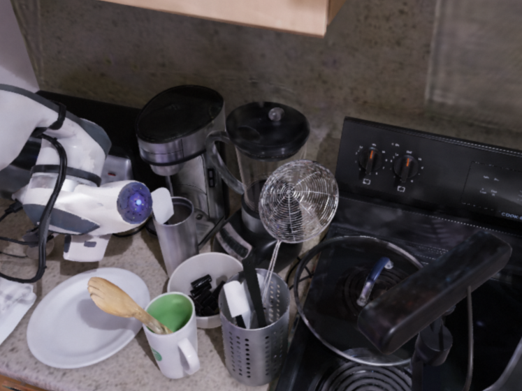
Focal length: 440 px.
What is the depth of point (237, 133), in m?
0.831
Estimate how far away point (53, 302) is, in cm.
89.3
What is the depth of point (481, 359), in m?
0.817
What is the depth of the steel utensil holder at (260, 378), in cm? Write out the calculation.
Real size: about 11.1 cm
Edge pixels: (222, 334), (288, 326)
Apparent size = sqrt((288 - 222)^2 + (334 - 326)^2) = 66 px
Depth = focal length * real size / apparent size = 440 * 11.1 / 66 = 74.0 cm
